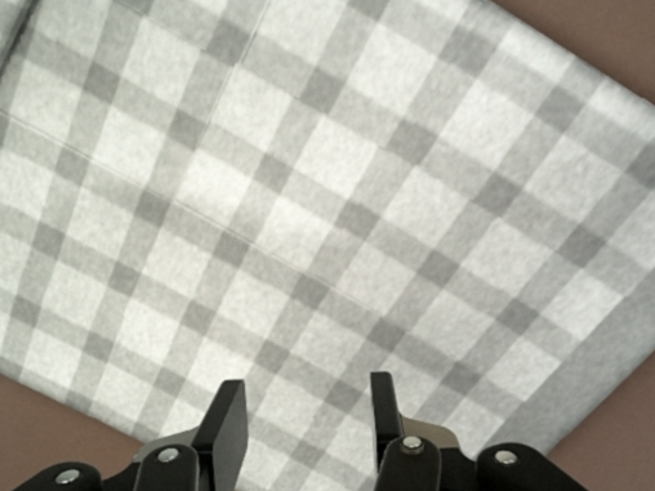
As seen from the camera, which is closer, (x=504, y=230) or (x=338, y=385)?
(x=504, y=230)

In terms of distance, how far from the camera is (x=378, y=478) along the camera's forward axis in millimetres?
107

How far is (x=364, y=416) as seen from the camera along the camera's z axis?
0.266 meters

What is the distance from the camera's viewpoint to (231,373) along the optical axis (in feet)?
0.885

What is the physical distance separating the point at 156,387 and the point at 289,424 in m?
0.070

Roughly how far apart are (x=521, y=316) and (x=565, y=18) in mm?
122

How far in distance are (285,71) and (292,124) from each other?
0.069 ft

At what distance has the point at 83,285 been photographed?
0.266 meters

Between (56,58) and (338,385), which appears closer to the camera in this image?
(56,58)

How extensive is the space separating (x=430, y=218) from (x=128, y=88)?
0.451 feet

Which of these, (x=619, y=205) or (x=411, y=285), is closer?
(x=619, y=205)

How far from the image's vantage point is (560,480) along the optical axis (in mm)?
101

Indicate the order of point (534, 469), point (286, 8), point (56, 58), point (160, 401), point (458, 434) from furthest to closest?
point (160, 401)
point (458, 434)
point (56, 58)
point (286, 8)
point (534, 469)

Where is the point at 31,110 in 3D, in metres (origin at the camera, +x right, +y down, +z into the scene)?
(-0.128, -0.059, 0.239)

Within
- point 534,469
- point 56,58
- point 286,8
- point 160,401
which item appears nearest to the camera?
point 534,469

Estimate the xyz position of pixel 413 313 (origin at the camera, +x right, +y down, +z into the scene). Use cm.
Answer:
(3.9, 3.0, 24.2)

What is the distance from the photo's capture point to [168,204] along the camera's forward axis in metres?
0.244

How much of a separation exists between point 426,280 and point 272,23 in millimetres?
123

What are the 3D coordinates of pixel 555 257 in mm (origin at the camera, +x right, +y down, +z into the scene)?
(95, 5, 222)

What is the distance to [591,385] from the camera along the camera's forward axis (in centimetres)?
24.0

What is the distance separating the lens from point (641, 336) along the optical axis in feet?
0.746

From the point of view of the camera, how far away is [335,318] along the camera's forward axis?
25.0 cm

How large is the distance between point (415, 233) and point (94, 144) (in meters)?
0.145
